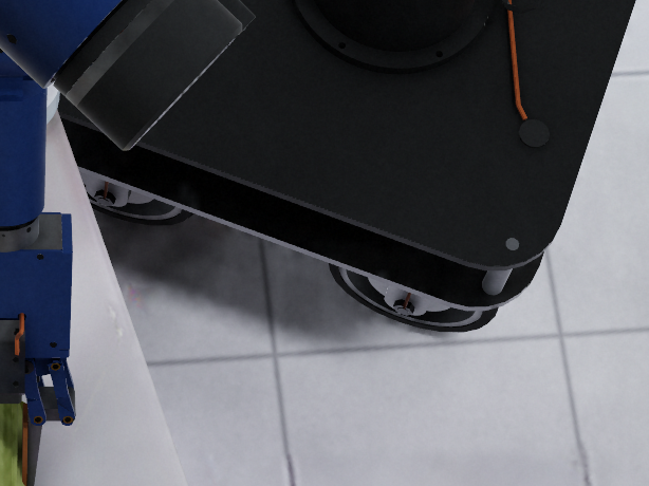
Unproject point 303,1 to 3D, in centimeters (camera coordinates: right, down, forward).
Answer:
(-1.9, -22.1, 233.4)

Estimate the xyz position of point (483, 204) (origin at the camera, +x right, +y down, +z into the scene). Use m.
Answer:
(0.143, -0.035, 2.288)

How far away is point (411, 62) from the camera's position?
7.620ft

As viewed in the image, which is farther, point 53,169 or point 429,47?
point 429,47

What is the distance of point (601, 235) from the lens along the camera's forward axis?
8.911 ft

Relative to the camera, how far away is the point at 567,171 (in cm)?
231.2

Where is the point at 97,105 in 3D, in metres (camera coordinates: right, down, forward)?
(-0.094, -0.057, 1.057)

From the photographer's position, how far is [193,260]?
2.644 m

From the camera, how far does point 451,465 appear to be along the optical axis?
2.590 m

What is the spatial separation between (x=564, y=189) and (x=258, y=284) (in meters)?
0.452

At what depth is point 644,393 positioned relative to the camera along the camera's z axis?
2649 mm

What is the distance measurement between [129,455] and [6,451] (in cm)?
8.8

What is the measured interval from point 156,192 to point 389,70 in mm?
244

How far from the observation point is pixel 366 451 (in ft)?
8.477

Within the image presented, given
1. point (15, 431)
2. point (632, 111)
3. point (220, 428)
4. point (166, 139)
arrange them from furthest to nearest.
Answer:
point (632, 111), point (220, 428), point (166, 139), point (15, 431)

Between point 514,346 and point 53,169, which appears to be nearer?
point 53,169

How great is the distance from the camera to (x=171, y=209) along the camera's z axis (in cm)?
257.8

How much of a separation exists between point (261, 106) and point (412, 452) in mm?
469

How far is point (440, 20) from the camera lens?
7.507 ft

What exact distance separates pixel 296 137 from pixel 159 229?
399 millimetres

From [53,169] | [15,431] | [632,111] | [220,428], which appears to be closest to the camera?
[15,431]

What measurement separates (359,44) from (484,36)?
0.398 feet

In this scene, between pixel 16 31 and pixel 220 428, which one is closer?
pixel 16 31
